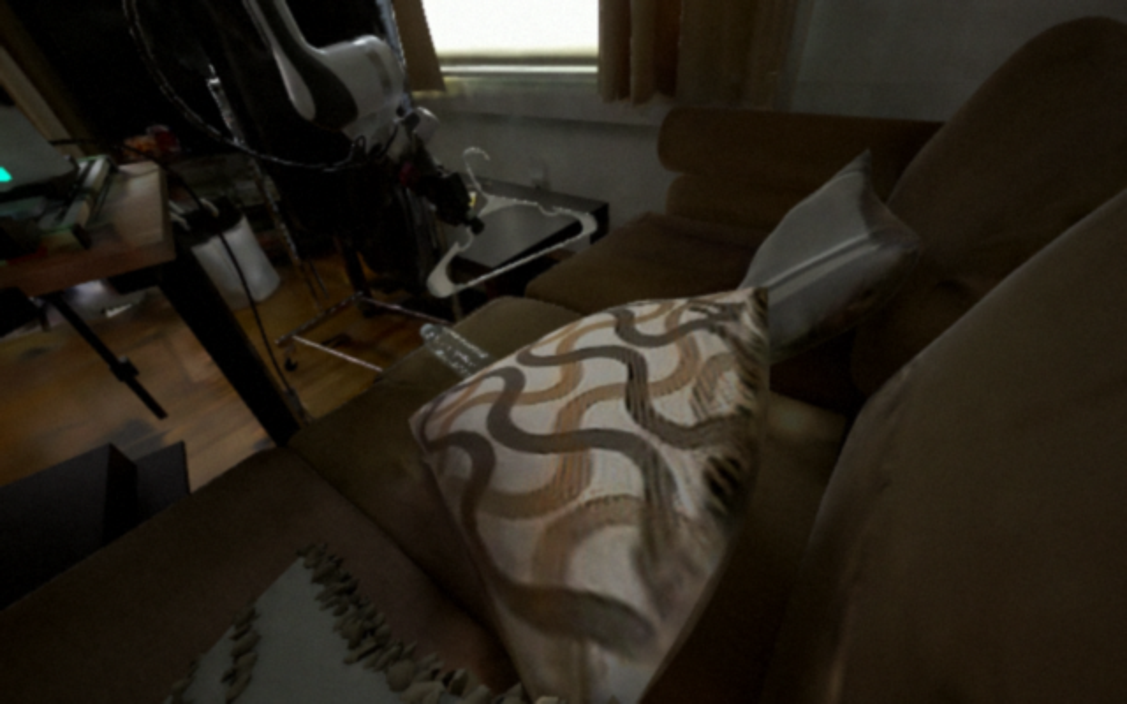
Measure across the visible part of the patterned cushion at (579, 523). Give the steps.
Real span: about 23.7 cm
Edge pixels: (470, 569), (764, 447)
Span in the image = sqrt((764 - 470)^2 + (569 - 447)^2) = 318 px
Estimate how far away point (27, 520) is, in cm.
82.6
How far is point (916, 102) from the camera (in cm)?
116.8
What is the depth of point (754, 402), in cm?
33.7
